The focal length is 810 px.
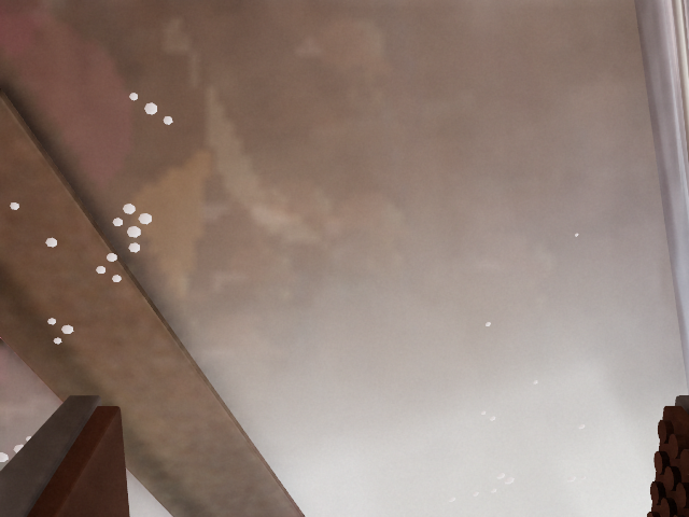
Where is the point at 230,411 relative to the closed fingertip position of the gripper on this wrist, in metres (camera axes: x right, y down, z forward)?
(-0.031, 0.007, 0.049)

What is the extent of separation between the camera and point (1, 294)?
145mm

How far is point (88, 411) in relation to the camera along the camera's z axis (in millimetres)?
108

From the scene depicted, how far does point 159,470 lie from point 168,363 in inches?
1.20

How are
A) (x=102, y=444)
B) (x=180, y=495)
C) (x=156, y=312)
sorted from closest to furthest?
(x=102, y=444) < (x=156, y=312) < (x=180, y=495)

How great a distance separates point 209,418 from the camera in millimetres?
172

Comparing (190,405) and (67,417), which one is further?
(190,405)

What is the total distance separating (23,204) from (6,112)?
0.016 metres

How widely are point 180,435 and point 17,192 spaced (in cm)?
6.5

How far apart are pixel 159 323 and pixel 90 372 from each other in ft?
0.057

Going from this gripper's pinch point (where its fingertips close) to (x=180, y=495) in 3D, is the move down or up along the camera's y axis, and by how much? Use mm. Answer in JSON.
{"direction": "down", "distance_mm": 27}

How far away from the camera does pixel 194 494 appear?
184 mm

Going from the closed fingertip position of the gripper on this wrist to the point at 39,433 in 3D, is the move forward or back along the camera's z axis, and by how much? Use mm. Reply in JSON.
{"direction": "back", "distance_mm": 24}

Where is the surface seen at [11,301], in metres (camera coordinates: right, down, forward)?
(-0.060, 0.008, 0.146)

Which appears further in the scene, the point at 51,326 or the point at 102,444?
the point at 51,326

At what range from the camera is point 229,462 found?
0.592 feet

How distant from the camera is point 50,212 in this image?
138mm

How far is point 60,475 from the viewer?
0.094 meters

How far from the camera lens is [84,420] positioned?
0.106 metres

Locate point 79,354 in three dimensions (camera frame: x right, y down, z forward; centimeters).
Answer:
(-5.1, 1.9, 15.6)

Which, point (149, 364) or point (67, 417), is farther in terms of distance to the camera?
point (149, 364)

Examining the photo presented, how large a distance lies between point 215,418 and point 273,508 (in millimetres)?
34

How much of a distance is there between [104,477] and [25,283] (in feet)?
0.174

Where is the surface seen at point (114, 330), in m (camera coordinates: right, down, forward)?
(-0.044, 0.014, 0.154)

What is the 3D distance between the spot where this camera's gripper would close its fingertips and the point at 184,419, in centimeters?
6.0

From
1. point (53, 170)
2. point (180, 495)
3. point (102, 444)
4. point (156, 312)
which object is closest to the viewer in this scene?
point (102, 444)

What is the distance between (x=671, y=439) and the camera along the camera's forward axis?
10.7cm
